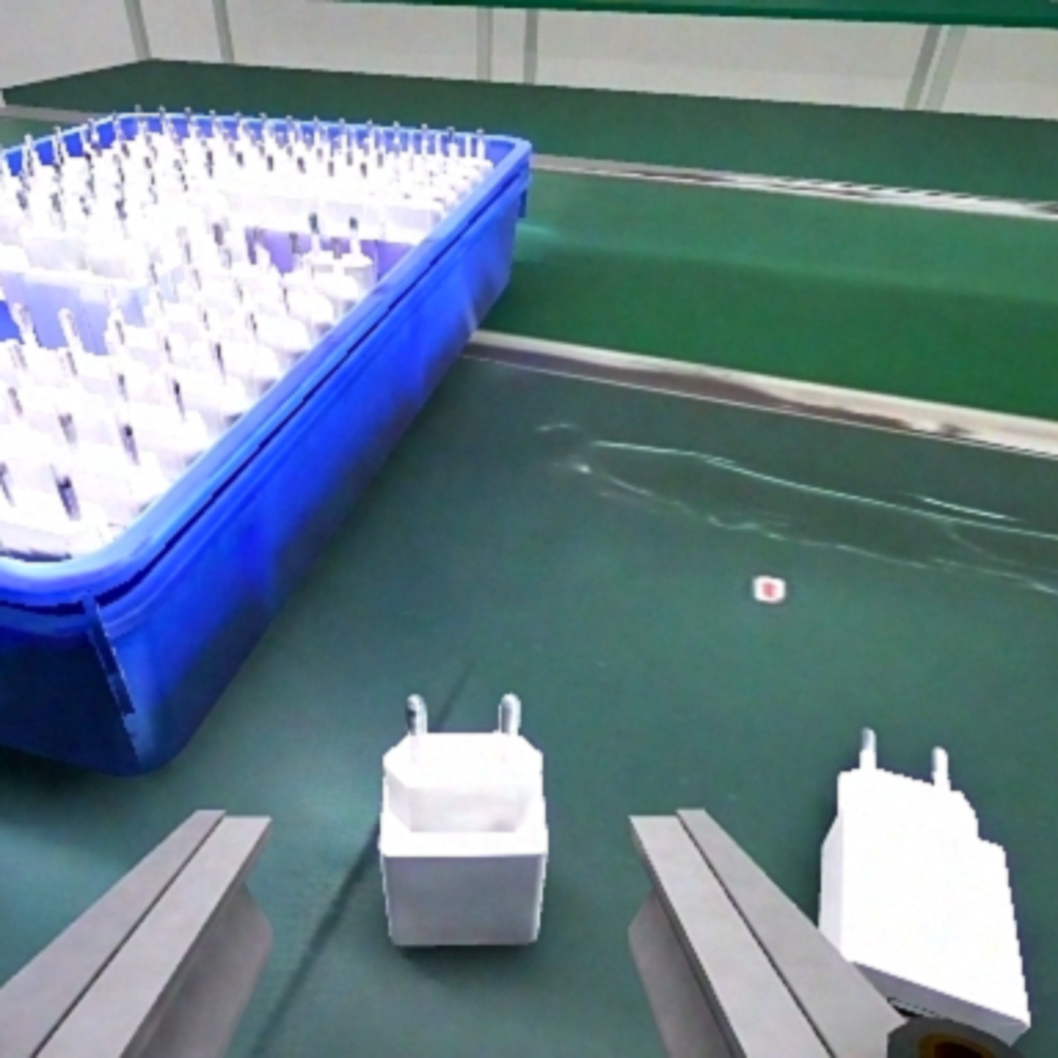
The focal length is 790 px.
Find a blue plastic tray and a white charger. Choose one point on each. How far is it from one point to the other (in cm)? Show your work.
Blue plastic tray: pixel (42, 585), depth ~ 18.3 cm
White charger: pixel (433, 885), depth ~ 18.1 cm
Difference across the image ~ 11.3 cm
Depth difference = 18.3 - 18.1 = 0.2 cm
Total distance = sqrt(difference across the image**2 + depth difference**2) = sqrt(11.3**2 + 0.2**2) = 11.3 cm
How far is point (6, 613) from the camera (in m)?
0.197
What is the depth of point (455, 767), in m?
0.171
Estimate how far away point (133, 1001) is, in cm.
8.0
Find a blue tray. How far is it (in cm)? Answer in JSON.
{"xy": [323, 464], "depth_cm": 30.2}
